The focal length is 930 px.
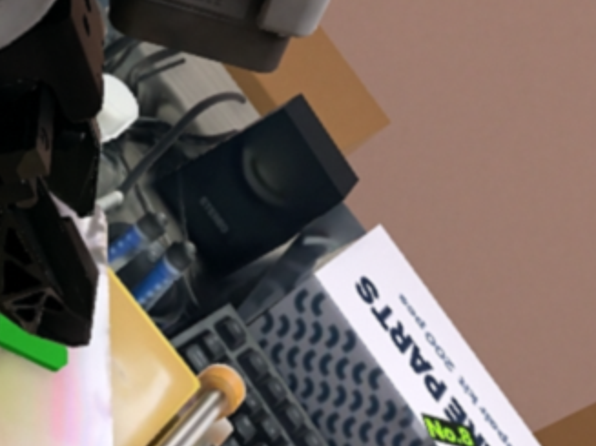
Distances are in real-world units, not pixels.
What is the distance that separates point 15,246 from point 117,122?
0.839 feet

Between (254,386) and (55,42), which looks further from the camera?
(254,386)

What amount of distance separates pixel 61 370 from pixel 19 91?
12.2cm

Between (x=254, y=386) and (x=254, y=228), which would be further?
(x=254, y=228)

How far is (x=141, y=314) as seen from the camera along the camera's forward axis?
355mm

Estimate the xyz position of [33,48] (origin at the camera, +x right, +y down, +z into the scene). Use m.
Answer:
(-0.060, -0.039, 0.208)

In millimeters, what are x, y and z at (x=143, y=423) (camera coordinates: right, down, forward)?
(-54, 71, 322)

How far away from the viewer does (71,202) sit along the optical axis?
1.004 ft

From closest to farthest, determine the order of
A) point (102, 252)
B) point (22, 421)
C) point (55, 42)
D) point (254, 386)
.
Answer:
1. point (55, 42)
2. point (22, 421)
3. point (102, 252)
4. point (254, 386)

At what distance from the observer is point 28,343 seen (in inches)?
11.55

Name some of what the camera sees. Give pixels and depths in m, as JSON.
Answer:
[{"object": "black speaker", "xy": [256, 190], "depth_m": 0.629}, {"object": "blue screwdriver", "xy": [163, 277], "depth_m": 0.429}]

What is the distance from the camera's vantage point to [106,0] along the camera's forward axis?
63.7 cm

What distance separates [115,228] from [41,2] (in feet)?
1.05

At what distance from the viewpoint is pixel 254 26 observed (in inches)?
8.33

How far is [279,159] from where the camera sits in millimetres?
629

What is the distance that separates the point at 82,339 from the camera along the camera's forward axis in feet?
0.89

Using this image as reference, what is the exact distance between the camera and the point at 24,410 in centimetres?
28.1

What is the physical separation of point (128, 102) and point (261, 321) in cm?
17.5
